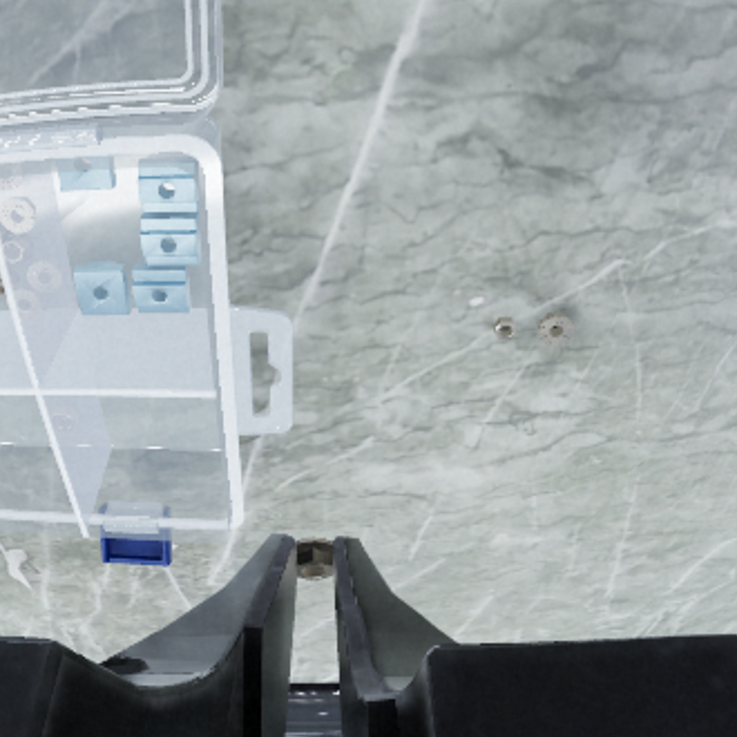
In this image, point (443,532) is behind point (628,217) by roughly 9.0 cm.
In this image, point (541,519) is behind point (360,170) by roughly 9.4 cm.
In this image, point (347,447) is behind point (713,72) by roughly 8.7 cm.
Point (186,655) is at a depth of 7.5 cm.
